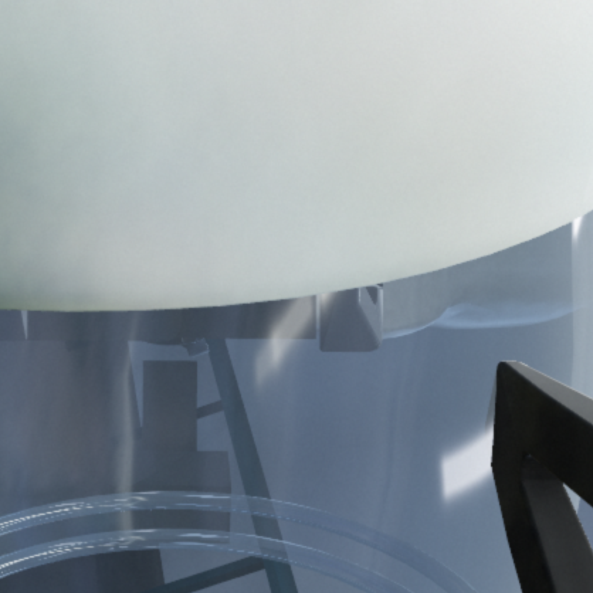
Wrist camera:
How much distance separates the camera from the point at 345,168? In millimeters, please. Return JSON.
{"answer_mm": 141}

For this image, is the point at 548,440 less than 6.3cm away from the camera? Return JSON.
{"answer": false}

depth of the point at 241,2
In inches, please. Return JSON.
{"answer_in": 5.2}

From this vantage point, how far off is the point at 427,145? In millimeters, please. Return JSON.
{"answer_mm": 145}

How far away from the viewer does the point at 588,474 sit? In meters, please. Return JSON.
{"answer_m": 0.135}

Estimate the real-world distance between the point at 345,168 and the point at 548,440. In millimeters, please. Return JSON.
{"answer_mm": 44}

